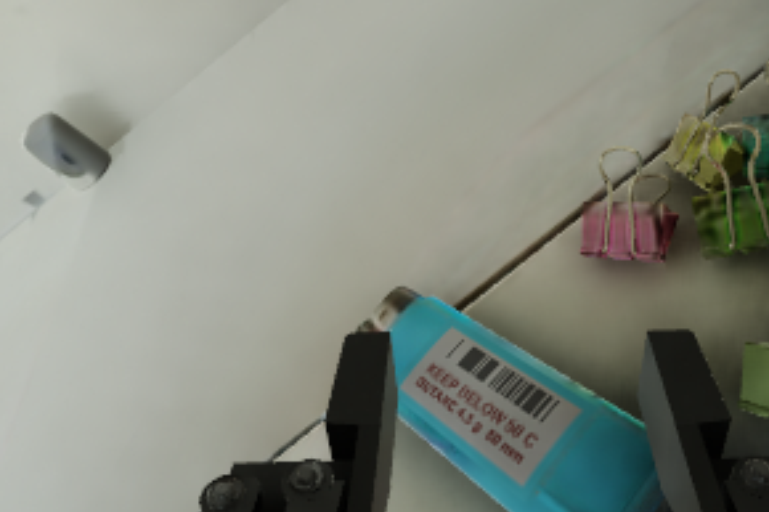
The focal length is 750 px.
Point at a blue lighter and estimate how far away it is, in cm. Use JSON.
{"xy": [515, 431], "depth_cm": 13.5}
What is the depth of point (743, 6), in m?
0.190
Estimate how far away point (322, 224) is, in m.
0.228
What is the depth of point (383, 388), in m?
0.109
